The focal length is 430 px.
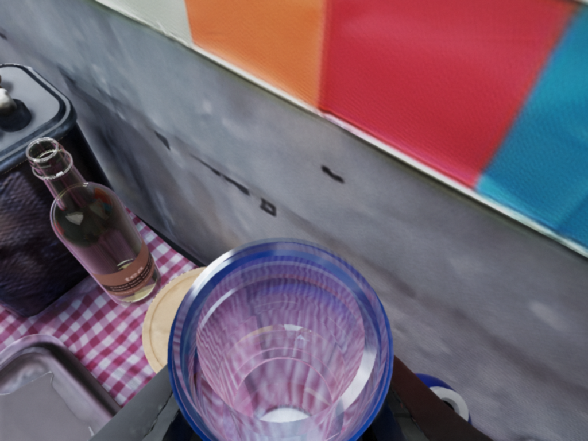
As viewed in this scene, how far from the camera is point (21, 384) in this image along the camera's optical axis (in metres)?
0.519

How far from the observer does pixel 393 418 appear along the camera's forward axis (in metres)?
0.061

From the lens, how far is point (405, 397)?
0.219 feet

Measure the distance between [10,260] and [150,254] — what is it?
151 millimetres

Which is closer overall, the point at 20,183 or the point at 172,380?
the point at 172,380

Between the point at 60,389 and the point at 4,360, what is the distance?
0.274 ft

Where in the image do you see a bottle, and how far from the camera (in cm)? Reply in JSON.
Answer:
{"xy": [86, 232], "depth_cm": 42.9}

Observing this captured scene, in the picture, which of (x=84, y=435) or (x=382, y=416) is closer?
(x=382, y=416)

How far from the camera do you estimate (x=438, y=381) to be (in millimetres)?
360

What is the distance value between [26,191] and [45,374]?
9.08 inches

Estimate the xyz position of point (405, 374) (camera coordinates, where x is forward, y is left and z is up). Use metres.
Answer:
(0.075, -0.019, -0.027)

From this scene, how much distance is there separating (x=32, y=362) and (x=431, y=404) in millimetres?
599

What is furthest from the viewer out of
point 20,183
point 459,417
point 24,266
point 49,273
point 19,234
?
point 49,273

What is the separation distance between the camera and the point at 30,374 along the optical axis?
1.725 ft

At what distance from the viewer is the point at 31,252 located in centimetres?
50.3

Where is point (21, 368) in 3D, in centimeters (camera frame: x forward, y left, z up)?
(52.9, 33.3, -18.1)

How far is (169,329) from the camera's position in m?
0.521

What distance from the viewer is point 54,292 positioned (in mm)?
576
